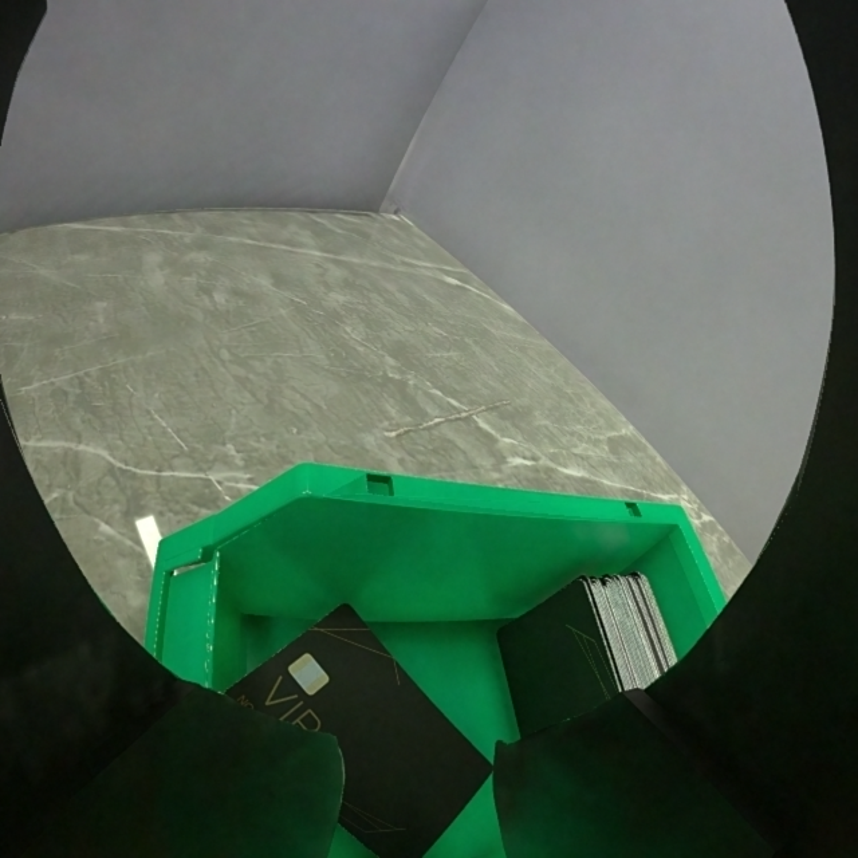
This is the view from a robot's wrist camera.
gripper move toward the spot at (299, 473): Left 28 millimetres, up 50 millimetres, forward 26 millimetres.
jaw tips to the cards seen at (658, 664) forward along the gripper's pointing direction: 55 millimetres.
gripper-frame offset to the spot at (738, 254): Right 229 millimetres, up 195 millimetres, forward 178 millimetres.
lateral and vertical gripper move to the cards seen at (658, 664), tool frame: Right 81 millimetres, down 19 millimetres.
